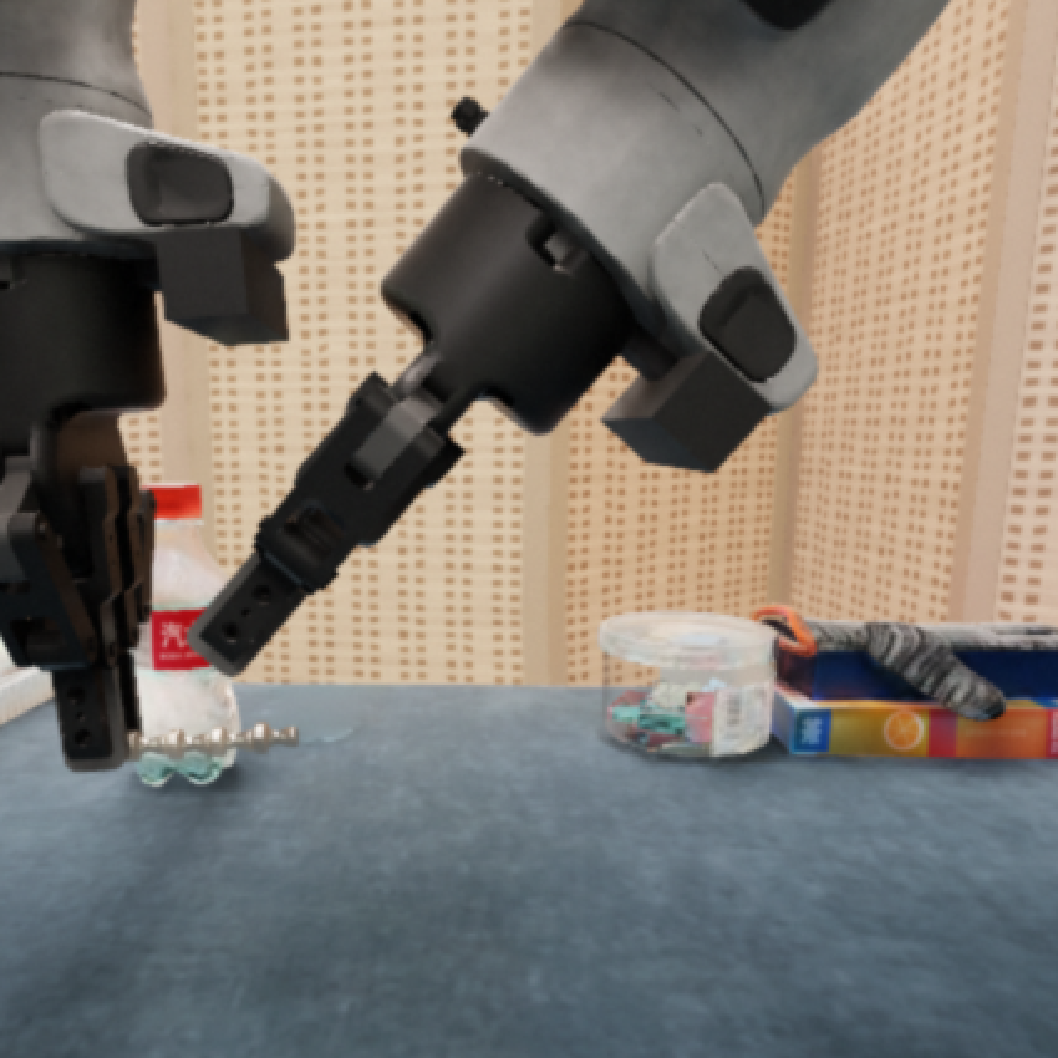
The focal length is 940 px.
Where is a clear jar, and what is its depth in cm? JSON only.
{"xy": [668, 728], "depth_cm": 52.9}
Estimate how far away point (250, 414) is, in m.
1.259
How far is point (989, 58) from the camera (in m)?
1.014
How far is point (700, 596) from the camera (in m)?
1.421
